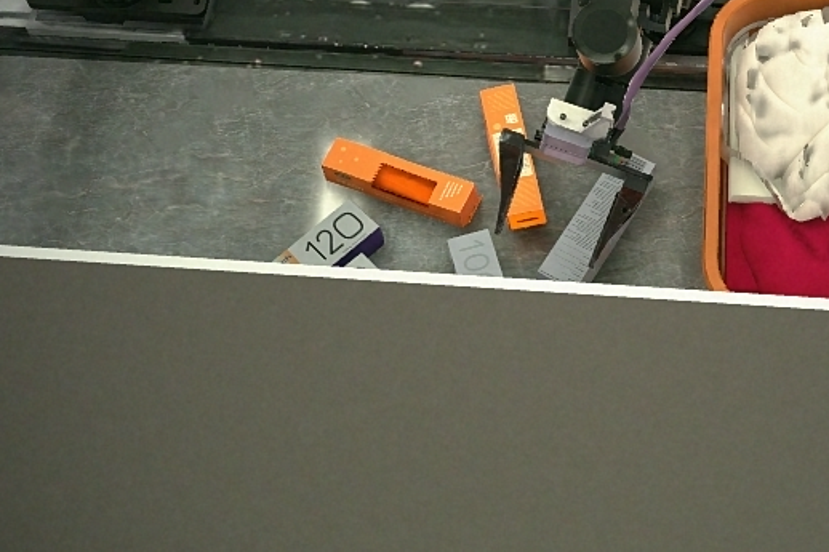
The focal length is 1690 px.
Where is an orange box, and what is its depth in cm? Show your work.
Location: (348, 165)
Edge pixels: (326, 156), (476, 208)
Size in pixels = √((476 - 326)² + (208 - 156)²) = 159 px
Physical size ≈ 16.6 cm
Depth = focal length × physical size / size in pixels = 1690 × 16.6 / 159 = 176.4 cm
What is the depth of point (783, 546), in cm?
93.6
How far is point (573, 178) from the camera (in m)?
1.782
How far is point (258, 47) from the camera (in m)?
1.892
